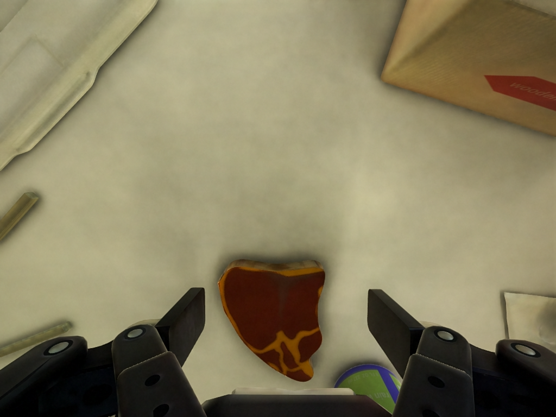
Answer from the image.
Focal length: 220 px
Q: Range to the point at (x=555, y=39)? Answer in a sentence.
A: The point at (x=555, y=39) sits 3 inches from the camera.
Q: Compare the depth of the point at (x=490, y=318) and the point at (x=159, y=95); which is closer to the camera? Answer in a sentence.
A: Of the point at (x=490, y=318) and the point at (x=159, y=95), the shallower in depth is the point at (x=159, y=95).
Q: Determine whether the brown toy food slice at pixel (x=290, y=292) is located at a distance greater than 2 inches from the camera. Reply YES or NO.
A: YES
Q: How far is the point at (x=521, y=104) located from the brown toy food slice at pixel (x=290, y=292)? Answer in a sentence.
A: A string stretched from the point at (x=521, y=104) to the brown toy food slice at pixel (x=290, y=292) would measure 6 inches.
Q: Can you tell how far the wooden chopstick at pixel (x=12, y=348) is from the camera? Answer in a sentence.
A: The depth at the wooden chopstick at pixel (x=12, y=348) is 6 inches.
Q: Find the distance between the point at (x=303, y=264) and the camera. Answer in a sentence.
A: By my estimate, the point at (x=303, y=264) is 5 inches from the camera.
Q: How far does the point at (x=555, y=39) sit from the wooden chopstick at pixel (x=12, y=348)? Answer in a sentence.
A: The direct distance between the wooden chopstick at pixel (x=12, y=348) and the point at (x=555, y=39) works out to 12 inches.
